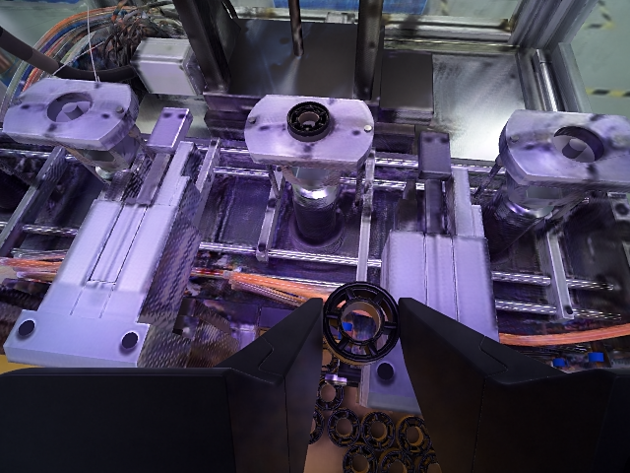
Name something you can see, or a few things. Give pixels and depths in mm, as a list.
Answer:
- bare stator [424, 450]: 236 mm

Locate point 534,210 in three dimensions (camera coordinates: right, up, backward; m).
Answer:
(0.153, 0.018, -0.221)

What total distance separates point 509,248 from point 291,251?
7.67 inches

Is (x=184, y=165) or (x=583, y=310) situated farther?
(x=583, y=310)

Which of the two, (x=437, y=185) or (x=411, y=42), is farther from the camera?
(x=411, y=42)

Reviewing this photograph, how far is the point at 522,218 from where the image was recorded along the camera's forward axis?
0.225m

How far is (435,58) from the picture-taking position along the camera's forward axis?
719 millimetres

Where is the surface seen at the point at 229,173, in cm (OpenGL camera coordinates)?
(-8.4, 6.2, -32.3)

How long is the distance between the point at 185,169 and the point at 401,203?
0.394 feet

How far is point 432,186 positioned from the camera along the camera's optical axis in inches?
6.90

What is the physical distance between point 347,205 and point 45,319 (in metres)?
0.260

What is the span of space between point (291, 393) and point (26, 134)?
9.61 inches

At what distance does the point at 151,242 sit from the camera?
0.161 metres

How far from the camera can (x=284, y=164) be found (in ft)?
0.642

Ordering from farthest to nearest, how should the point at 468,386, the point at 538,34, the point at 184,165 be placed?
the point at 538,34 → the point at 184,165 → the point at 468,386

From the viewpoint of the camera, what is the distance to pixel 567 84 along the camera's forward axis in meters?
0.586

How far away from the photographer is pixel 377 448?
0.238 metres

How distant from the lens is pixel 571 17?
612mm
